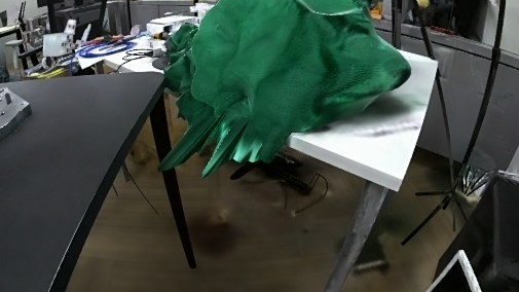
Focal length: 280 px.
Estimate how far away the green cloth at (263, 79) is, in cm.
44.5
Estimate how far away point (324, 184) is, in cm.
135.0
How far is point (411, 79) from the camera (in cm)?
63.4
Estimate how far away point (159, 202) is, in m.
1.24
